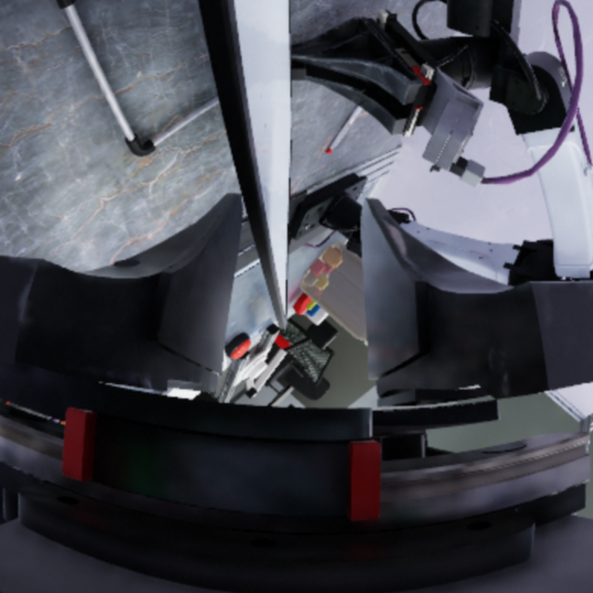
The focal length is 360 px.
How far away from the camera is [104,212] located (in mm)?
260

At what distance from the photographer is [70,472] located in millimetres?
29

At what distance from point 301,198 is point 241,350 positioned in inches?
15.97

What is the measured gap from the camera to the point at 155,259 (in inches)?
3.31

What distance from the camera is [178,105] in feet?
0.778

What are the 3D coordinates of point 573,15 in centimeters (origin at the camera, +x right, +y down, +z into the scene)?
(20.1, -18.8, 14.0)

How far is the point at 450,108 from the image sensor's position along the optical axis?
0.213 meters

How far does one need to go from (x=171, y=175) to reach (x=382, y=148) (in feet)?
1.711

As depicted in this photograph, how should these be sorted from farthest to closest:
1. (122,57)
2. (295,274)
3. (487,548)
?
(295,274) → (122,57) → (487,548)

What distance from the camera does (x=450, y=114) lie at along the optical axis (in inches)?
8.33

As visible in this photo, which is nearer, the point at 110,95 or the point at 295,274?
the point at 110,95

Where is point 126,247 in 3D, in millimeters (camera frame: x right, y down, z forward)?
(-163, -42, 315)

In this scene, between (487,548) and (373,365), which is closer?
(487,548)

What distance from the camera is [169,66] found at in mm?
201

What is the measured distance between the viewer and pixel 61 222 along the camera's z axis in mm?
230

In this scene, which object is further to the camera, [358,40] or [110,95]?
[358,40]

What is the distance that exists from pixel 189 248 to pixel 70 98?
0.167 metres

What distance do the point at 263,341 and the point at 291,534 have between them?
1.024 m

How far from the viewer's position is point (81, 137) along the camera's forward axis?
0.631 feet

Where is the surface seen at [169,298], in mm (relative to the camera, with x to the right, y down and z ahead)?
(-27, 1, 73)

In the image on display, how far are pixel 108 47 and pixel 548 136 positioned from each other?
14.08 inches

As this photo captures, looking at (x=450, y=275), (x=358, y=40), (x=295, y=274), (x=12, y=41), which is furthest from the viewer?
(x=295, y=274)

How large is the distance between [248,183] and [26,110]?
175 mm
